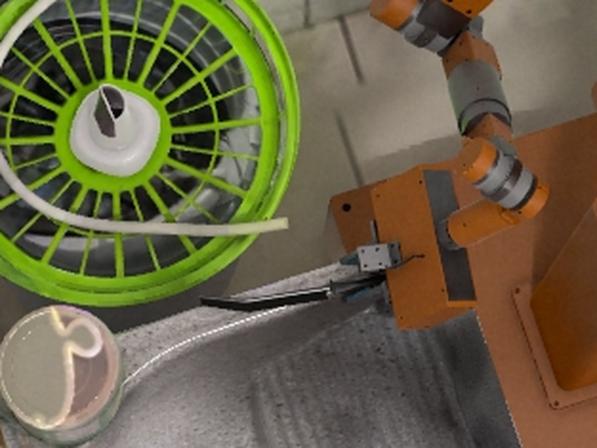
How far does the green plastic basket seen at x=256, y=208 sit from the spot at x=384, y=290?
The distance is about 0.40 m.
What's the distance to the green plastic basket seen at x=256, y=208 from the camera position?
I'd estimate 3.57 m.
Would you say the green tin can seen at x=52, y=389 is behind the spot at x=60, y=92, depth-wise, from the camera's view? Yes or no?
No
How far into the scene is the spot at x=227, y=403, counting from the camera?
Estimated at 3.40 m.
From the camera, how far is the spot at x=512, y=407?
3.94 m or so.
Hey, which is nearer the camera, the spot at x=395, y=73 or the spot at x=384, y=290?
The spot at x=384, y=290 is nearer.
